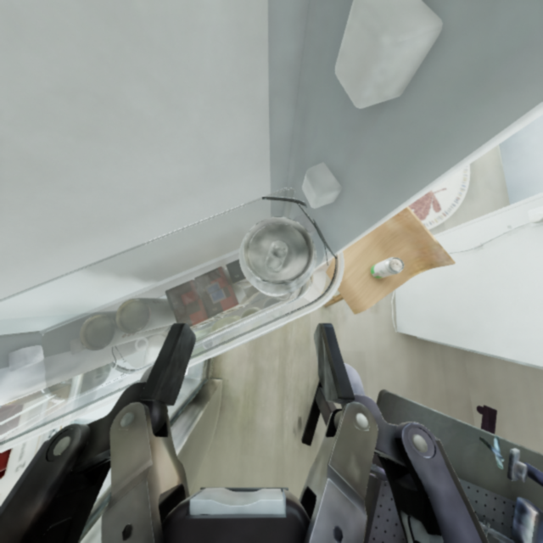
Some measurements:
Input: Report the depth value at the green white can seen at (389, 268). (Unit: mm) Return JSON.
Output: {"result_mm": 630}
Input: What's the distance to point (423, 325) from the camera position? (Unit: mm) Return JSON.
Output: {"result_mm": 1051}
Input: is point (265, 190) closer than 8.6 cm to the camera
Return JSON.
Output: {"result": false}
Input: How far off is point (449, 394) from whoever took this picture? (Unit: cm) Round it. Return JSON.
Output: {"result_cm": 119}
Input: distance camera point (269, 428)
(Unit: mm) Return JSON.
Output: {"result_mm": 1146}
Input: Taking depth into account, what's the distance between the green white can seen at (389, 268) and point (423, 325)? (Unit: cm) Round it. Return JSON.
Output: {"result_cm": 75}
